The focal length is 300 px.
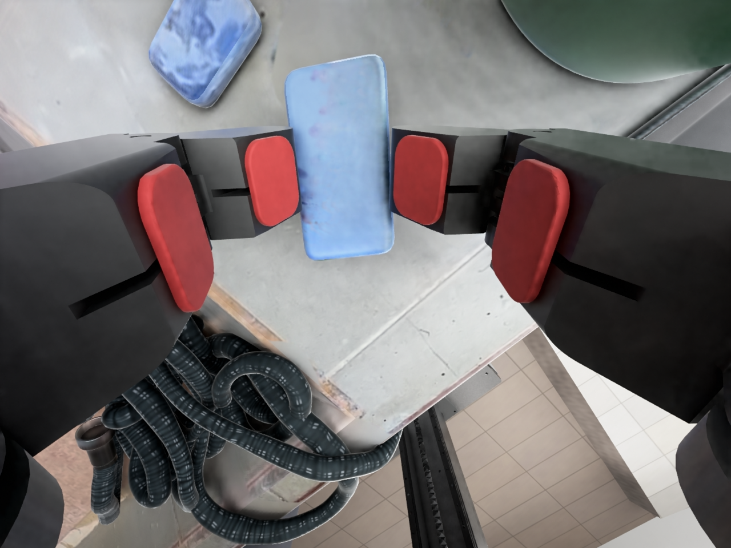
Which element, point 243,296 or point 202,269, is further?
point 243,296

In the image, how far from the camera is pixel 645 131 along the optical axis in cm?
20.8

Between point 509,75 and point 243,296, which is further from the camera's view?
point 243,296

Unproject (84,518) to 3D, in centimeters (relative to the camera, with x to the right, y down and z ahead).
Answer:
(-42.8, 37.2, 45.2)

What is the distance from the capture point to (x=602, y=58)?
17.4 cm

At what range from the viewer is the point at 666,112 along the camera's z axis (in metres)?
0.21

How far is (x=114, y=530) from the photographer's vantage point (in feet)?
1.42

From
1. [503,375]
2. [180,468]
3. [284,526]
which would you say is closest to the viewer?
[180,468]

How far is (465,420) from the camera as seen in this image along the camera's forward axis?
4.936 ft

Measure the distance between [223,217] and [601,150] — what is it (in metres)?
0.12

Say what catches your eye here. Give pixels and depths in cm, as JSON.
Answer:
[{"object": "blue marbled soap bar", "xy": [193, 67], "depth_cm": 18.5}, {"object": "dark corrugated hose", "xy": [105, 479], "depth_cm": 33.4}, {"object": "hose connector", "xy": [97, 443], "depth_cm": 30.8}]

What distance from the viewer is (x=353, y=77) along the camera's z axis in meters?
0.14

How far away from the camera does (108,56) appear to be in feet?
0.67

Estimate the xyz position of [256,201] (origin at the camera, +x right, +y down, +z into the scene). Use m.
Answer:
(-0.043, -0.028, 0.116)

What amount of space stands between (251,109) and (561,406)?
5.961 feet

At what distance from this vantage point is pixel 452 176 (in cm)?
11.2

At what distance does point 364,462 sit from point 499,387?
4.543 feet

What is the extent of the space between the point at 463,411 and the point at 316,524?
53.22 inches
